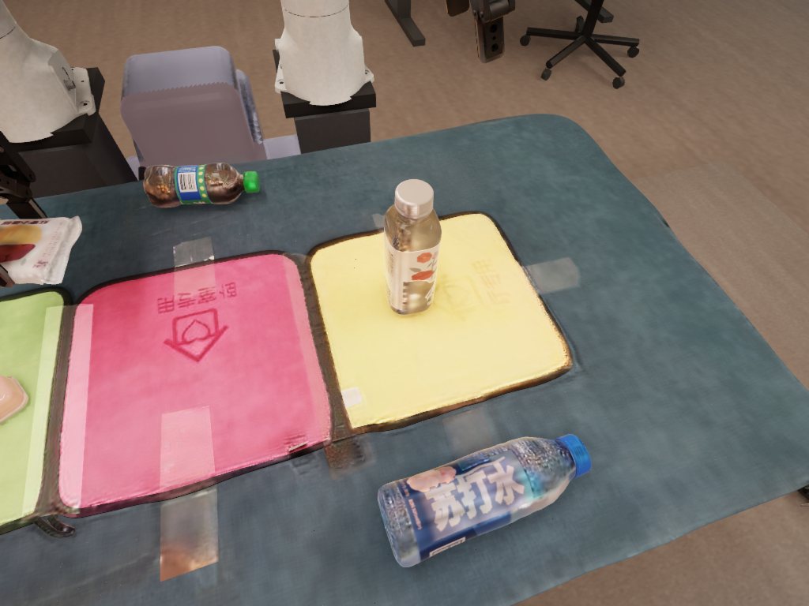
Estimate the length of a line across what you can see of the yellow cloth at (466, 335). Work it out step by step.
Actual size ≈ 29.6 cm
Edges: (326, 349), (559, 326)
Size in the image = √((559 - 326)² + (349 - 326)²) = 234 px
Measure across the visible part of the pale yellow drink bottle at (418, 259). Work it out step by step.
Actual size ≈ 6.5 cm
Edges: (383, 259), (438, 259)
Size in the image = 438 - 383 = 55 px
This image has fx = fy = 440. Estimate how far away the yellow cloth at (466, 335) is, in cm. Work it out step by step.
Distance = focal length × actual size / size in the image = 440 × 29.6 / 234 = 55.7 cm
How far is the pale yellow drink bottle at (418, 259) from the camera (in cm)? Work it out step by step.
Distance = focal length × actual size / size in the image = 440 × 6.5 / 55 = 52.0 cm
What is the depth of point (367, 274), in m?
0.608
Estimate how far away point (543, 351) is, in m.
0.547
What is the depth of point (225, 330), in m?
0.553
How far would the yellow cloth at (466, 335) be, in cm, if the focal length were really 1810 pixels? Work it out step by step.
Distance = focal length × actual size / size in the image = 1810 × 29.6 / 234 = 229.0 cm
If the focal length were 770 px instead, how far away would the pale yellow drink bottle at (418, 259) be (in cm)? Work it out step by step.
Distance = focal length × actual size / size in the image = 770 × 6.5 / 55 = 91.0 cm
